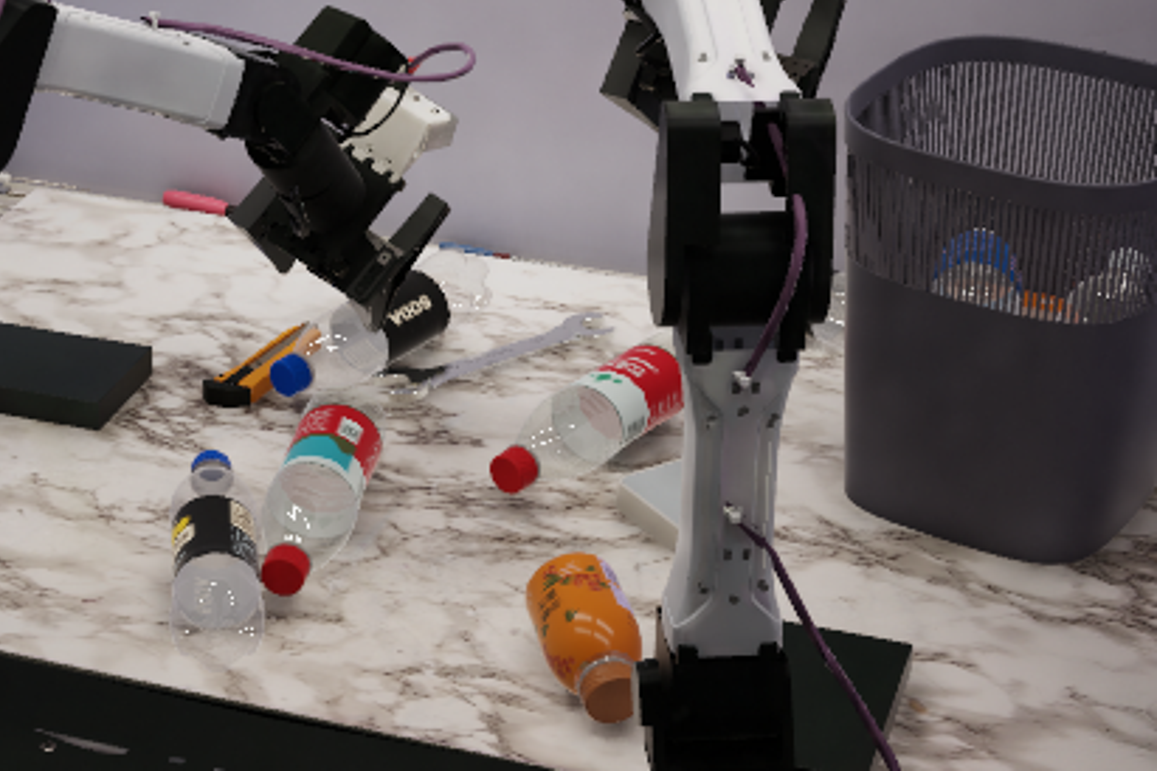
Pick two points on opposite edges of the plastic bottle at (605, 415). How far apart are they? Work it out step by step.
Real size ≈ 6.0 cm
Edges: (583, 377), (623, 446)
Size in the image = √((623 - 583)² + (446 - 377)²) = 80 px
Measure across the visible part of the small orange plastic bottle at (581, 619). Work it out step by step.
Real size ≈ 6.4 cm
Edges: (538, 639), (627, 599)
Size in the image = √((627 - 538)² + (639 - 599)²) = 98 px
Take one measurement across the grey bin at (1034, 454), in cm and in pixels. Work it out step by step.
Real size ≈ 39.1 cm
Edges: (1000, 33), (1000, 556)
Size in the image = 556 - 33 = 523 px
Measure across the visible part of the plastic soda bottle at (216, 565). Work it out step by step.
Real size ≈ 5.8 cm
Edges: (172, 565), (258, 565)
Size in the image = 258 - 172 = 86 px
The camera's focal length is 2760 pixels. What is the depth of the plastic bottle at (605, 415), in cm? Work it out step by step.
Distance = focal length · real size / size in the image = 2760 · 6.0 / 80 = 207.0 cm
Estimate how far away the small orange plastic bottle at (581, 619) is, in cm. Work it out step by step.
Distance = focal length · real size / size in the image = 2760 · 6.4 / 98 = 180.2 cm
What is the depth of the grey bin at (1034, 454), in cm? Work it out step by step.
Distance = focal length · real size / size in the image = 2760 · 39.1 / 523 = 206.3 cm
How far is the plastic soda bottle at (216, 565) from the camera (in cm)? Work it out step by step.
Distance = focal length · real size / size in the image = 2760 · 5.8 / 86 = 186.1 cm
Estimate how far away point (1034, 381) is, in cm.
187.9
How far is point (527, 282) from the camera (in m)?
2.359
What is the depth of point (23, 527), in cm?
199.1
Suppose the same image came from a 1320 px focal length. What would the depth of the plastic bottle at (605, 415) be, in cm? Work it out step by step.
Distance = focal length · real size / size in the image = 1320 · 6.0 / 80 = 99.0 cm
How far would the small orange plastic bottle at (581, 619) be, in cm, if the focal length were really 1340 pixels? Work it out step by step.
Distance = focal length · real size / size in the image = 1340 · 6.4 / 98 = 87.5 cm
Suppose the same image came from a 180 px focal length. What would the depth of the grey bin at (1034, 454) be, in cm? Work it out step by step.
Distance = focal length · real size / size in the image = 180 · 39.1 / 523 = 13.5 cm
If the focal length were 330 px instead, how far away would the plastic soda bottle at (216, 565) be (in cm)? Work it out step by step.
Distance = focal length · real size / size in the image = 330 · 5.8 / 86 = 22.3 cm
